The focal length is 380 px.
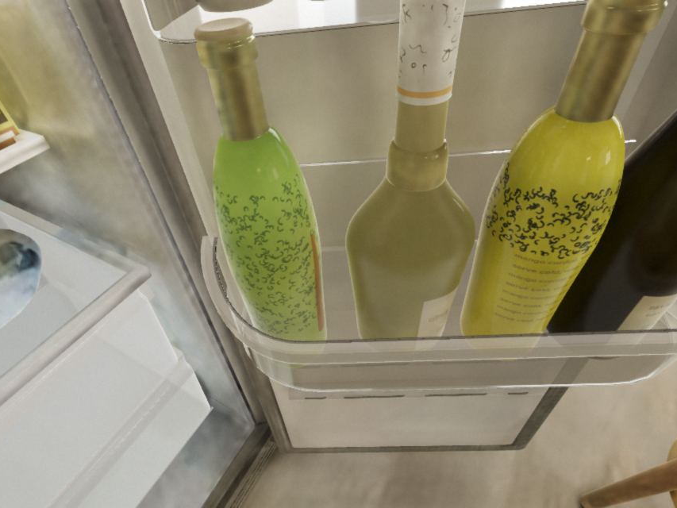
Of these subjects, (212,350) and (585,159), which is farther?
(212,350)

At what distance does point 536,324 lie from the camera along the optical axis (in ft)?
0.976

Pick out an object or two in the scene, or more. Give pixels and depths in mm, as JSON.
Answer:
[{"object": "green bottle", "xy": [260, 234], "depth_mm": 227}, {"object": "yellow bottle", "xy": [570, 175], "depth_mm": 214}, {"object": "pale wine bottle", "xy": [430, 223], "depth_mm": 240}]

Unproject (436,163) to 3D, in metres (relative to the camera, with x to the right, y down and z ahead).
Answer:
(0.054, -0.050, 0.217)

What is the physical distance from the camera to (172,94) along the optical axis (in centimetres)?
24.5

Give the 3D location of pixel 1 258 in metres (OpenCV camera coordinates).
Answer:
(-0.404, 0.005, 0.433)

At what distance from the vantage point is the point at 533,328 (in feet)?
0.987

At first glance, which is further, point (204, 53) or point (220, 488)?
point (220, 488)

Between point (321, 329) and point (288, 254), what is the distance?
0.106 meters

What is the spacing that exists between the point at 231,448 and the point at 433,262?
69.4 cm

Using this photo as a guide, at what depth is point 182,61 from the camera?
25.3 cm

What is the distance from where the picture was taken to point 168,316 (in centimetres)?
64.0

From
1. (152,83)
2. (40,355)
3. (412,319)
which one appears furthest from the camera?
(40,355)

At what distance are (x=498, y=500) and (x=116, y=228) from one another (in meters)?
0.892

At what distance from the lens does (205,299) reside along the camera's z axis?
53.5 cm

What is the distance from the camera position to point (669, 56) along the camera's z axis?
32.6 centimetres

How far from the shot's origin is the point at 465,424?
689mm

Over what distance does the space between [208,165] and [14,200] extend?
1.998 feet
